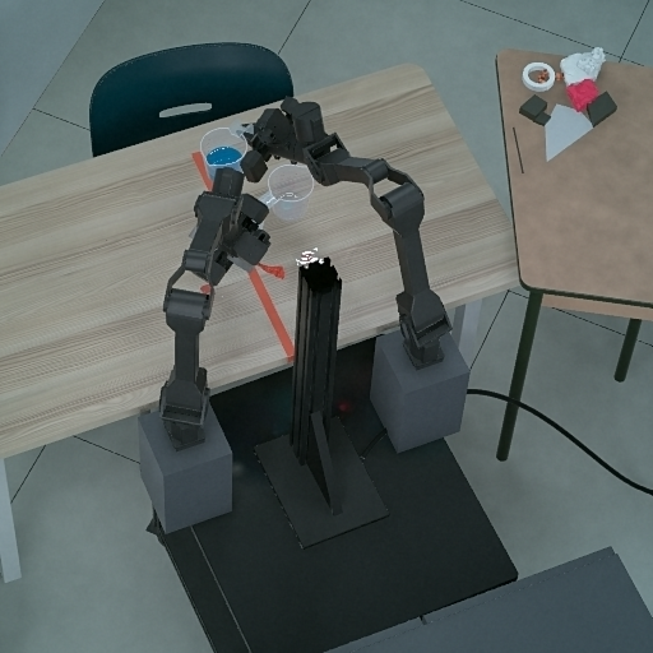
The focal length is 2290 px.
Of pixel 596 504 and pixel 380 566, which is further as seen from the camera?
pixel 596 504

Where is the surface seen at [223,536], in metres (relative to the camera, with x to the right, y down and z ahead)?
(-0.203, 0.414, 4.524)

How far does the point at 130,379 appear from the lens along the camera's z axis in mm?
4438

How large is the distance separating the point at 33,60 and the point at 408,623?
201.4cm

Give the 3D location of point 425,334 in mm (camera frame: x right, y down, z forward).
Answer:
(190, 16, 4409)

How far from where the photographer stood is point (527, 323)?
15.588ft

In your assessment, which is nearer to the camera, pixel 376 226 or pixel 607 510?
pixel 376 226

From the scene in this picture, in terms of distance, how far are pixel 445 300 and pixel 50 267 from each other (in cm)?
79.1

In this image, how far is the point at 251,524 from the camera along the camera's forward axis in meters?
4.541

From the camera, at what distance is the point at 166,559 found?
505.6cm

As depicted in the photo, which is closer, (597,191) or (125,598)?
(597,191)

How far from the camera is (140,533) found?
16.691 ft

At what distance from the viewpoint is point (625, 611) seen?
427.6 centimetres

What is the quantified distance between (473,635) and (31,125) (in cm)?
207.3

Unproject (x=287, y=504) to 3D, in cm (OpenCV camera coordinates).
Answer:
(-7.7, 35.4, 455.8)

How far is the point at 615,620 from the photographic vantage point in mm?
4265

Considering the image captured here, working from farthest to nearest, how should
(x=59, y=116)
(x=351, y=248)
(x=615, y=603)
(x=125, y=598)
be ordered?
(x=59, y=116)
(x=125, y=598)
(x=351, y=248)
(x=615, y=603)

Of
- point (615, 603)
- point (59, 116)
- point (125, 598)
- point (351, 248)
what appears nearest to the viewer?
point (615, 603)

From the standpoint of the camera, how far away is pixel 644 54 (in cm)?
590.9

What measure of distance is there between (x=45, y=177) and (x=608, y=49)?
1832mm

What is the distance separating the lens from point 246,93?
4884mm

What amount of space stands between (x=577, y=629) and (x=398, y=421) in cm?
57.9

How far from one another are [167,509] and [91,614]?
63.4 centimetres
